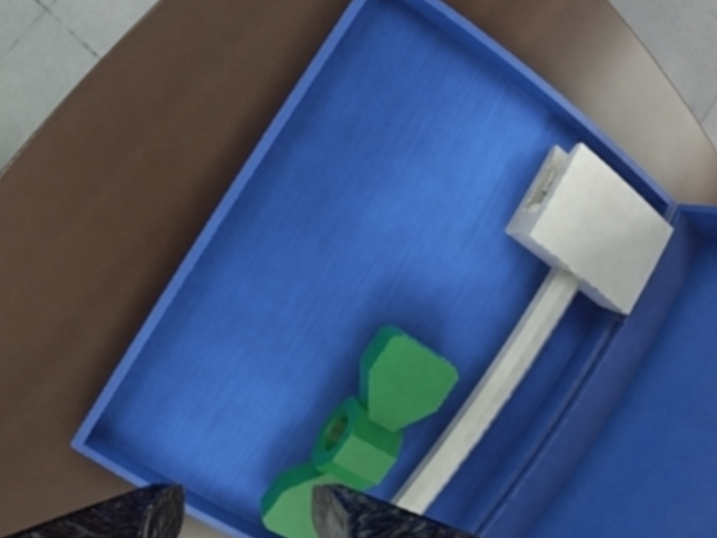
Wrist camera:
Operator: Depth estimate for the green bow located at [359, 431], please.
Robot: 0.153 metres
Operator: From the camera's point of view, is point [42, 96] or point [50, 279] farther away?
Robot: point [42, 96]
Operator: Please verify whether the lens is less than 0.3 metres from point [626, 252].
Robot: yes
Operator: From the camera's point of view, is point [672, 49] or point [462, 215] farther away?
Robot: point [672, 49]
